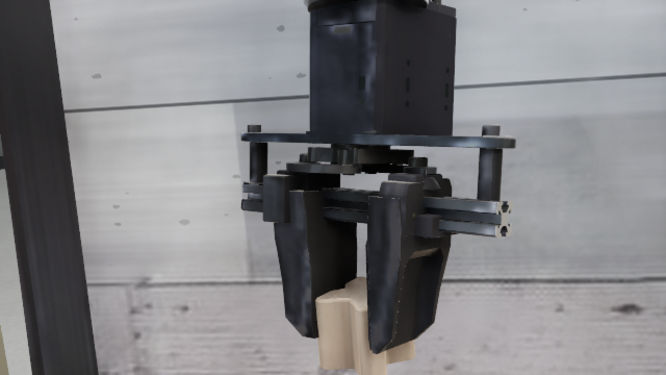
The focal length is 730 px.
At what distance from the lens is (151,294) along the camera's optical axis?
1.192ft

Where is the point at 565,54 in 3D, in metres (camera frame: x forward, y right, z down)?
(0.305, 0.097, -0.056)

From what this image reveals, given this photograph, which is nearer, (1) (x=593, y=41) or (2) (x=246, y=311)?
(1) (x=593, y=41)

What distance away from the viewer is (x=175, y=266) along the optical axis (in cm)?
35.8

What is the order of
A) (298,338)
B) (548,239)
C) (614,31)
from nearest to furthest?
(614,31) → (548,239) → (298,338)

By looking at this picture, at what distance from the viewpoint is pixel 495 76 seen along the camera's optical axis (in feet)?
1.023

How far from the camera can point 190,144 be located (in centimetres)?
34.3

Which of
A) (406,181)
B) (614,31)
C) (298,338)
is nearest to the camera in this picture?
(406,181)

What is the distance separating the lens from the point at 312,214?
23.3 cm

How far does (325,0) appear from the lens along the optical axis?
0.216 m

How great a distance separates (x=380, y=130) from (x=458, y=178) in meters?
0.116

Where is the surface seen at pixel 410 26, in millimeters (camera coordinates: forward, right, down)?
(225, 24, -50)

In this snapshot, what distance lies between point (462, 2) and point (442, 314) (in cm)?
14.0

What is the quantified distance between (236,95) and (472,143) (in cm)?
16.0

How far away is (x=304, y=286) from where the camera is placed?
0.770 feet

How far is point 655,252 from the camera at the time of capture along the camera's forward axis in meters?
0.315

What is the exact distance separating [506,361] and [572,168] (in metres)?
0.095

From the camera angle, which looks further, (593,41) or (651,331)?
(651,331)

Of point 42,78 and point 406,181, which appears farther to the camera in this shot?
point 42,78

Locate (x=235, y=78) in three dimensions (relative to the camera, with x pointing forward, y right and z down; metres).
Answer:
(0.333, -0.044, -0.050)

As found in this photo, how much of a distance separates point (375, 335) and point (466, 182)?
4.94 inches

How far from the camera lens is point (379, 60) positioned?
21.5cm

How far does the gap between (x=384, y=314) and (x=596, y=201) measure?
14.5 centimetres
